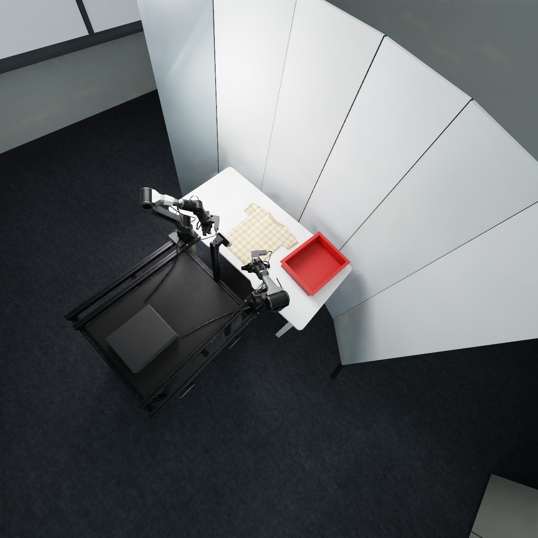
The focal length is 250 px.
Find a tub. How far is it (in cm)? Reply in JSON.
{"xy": [313, 262], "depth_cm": 173.7}
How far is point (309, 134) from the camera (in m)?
1.479
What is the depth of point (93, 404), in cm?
184.9
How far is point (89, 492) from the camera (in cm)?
165.8
